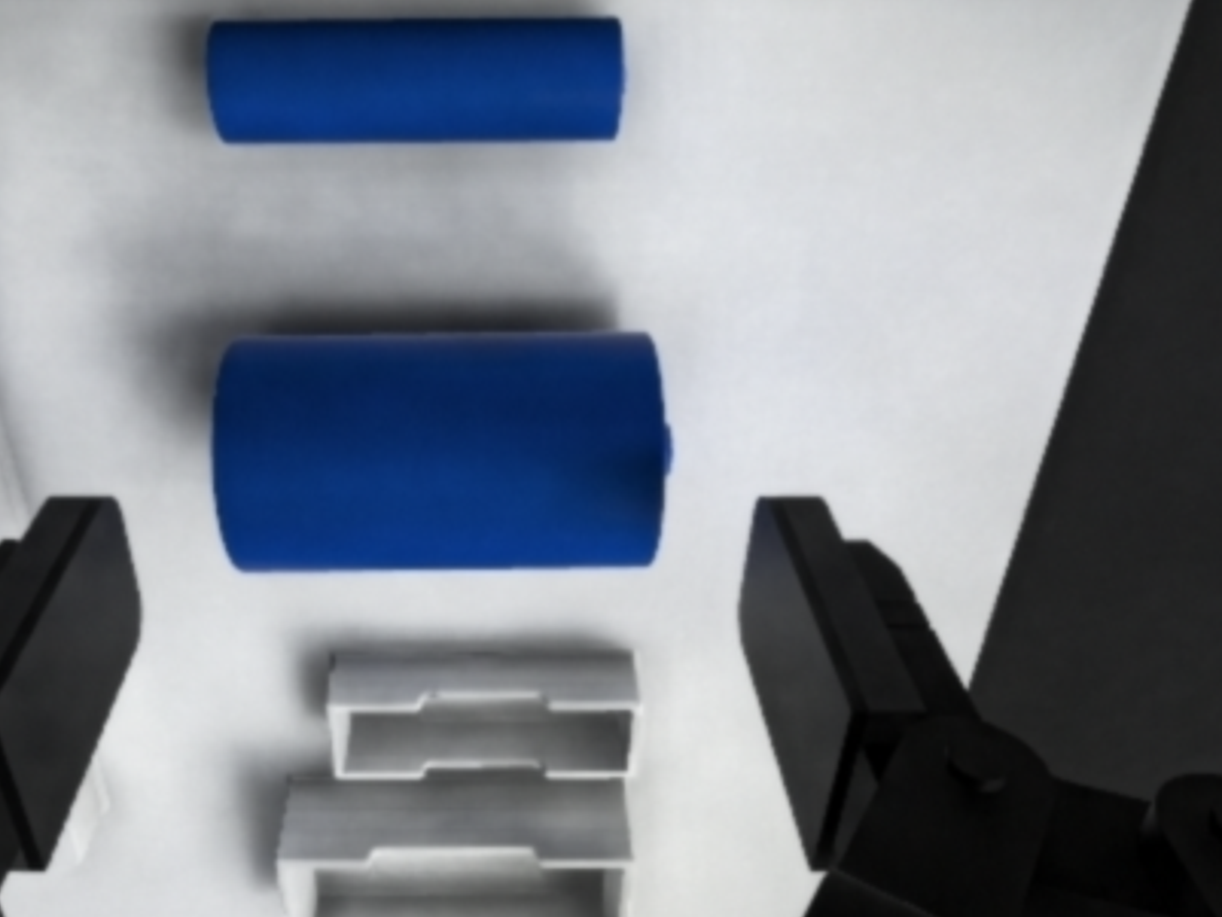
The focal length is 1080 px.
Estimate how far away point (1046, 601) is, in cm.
19.8
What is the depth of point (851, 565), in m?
0.112
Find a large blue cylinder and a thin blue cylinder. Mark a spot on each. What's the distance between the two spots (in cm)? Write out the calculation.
Large blue cylinder: pixel (592, 424), depth ≈ 13.6 cm
Thin blue cylinder: pixel (425, 71), depth ≈ 12.7 cm
Gap across the image ≈ 4.6 cm
Depth gap = 13.6 - 12.7 = 0.9 cm
Distance = √(gap across the image² + depth gap²) = √(4.6² + 0.9²) = 4.7 cm
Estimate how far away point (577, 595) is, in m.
0.188
